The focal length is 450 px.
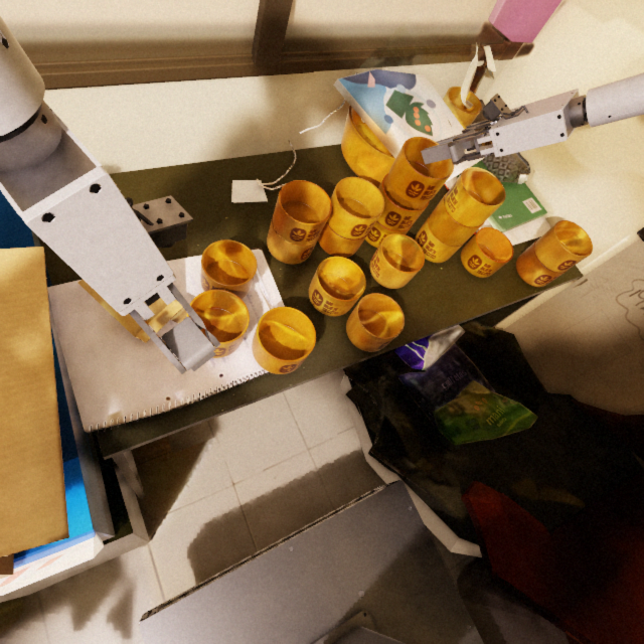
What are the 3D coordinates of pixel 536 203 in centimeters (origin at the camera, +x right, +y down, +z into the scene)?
(49.3, -27.1, 103.2)

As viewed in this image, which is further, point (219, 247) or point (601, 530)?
point (601, 530)

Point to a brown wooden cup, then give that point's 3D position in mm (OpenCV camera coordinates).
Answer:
(230,268), at (-146, -86, 722)

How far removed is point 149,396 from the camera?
24.10 inches

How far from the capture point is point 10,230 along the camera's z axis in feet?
2.02

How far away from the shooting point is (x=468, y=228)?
2.569ft

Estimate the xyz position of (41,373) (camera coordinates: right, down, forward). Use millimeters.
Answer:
(-248, 46, 399)

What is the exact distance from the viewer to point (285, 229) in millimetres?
707

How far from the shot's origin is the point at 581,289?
99.9 cm

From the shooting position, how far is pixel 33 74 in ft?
0.60

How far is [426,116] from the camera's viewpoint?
2.936 feet

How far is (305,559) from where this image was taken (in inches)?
34.32

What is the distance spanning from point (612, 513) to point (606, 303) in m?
0.42

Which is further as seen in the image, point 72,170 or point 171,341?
point 171,341

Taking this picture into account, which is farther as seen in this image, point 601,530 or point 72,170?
point 601,530

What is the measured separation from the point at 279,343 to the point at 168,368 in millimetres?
163

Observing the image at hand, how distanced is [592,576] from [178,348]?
873 millimetres

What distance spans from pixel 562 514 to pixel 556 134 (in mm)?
756
